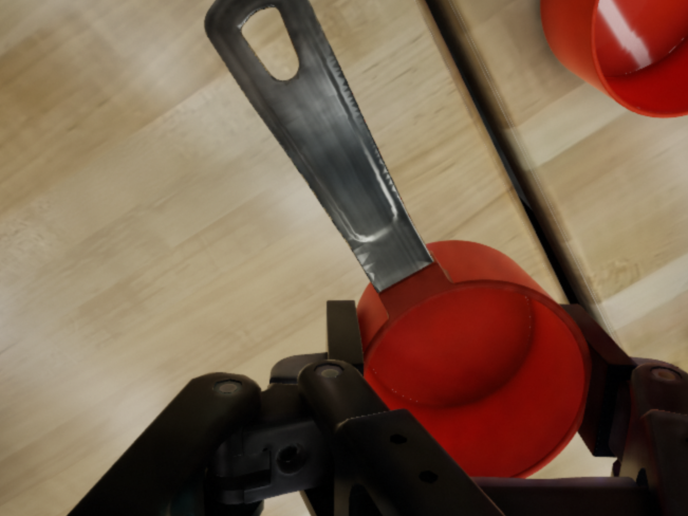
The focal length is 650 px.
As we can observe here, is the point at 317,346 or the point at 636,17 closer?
the point at 636,17

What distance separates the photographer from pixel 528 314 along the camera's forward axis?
0.173 metres

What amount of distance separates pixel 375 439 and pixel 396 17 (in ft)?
0.710

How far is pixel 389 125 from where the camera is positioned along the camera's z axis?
0.294 m

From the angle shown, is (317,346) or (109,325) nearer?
(109,325)

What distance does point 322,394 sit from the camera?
0.113 meters

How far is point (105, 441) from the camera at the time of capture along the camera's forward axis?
1.186ft

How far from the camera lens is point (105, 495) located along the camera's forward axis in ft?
0.289

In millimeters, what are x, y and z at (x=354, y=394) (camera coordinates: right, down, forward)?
(2, 24, 114)

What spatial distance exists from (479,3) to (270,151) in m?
0.110

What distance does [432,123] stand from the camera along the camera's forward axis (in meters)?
0.297

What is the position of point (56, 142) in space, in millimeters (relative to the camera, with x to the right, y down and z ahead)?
(-120, -48, 271)

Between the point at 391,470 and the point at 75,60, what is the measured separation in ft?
0.748

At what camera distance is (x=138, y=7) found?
25.0cm

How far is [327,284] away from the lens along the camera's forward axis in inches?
13.14

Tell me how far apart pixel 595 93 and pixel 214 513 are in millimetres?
266

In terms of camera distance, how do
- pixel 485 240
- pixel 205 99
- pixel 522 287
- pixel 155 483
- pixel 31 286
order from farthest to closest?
pixel 485 240 → pixel 31 286 → pixel 205 99 → pixel 522 287 → pixel 155 483
